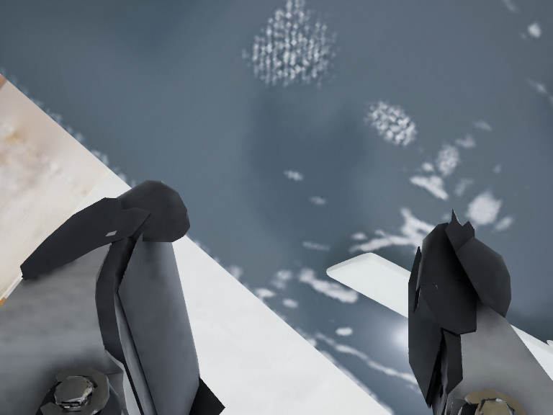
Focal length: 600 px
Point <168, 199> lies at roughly 10.2 cm from the camera.
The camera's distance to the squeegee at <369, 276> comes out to 28.0 cm.
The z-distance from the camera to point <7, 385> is 8.6 cm.
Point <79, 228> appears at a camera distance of 9.6 cm.
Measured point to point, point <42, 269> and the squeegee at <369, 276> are 20.7 cm apart.
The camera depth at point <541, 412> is 9.0 cm.
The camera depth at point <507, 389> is 9.3 cm.
